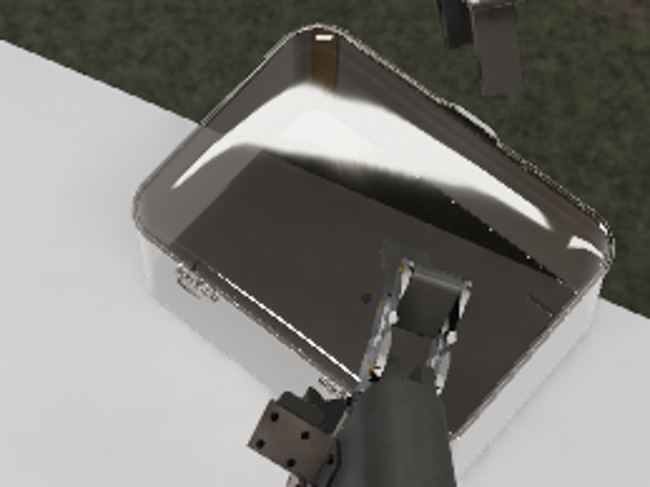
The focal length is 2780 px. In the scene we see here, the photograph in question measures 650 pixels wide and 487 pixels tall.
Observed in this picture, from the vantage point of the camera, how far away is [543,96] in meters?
2.48

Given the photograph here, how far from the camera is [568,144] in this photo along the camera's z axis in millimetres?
2464

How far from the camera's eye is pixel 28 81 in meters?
1.71

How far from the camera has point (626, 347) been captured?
1635 mm

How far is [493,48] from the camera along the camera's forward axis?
59.28 inches

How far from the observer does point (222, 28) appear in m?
2.51

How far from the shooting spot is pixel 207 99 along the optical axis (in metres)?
2.48

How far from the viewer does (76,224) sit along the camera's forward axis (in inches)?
65.59
